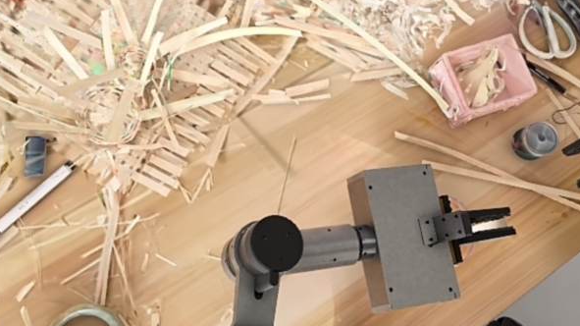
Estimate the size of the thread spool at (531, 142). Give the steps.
True size ≈ 6.2 cm
Endpoints: (514, 151), (556, 131)
Apparent size = √((556 − 514)² + (151 − 131)²) = 47 px
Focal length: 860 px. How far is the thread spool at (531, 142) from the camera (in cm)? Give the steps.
Distance = focal length × true size / apparent size = 860 × 6.2 / 47 = 113.4 cm
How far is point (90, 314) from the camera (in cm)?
101.1
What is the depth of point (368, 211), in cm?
89.2
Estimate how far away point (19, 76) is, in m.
1.095
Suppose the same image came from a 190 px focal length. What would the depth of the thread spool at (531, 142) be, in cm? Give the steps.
Distance = focal length × true size / apparent size = 190 × 6.2 / 47 = 25.1 cm
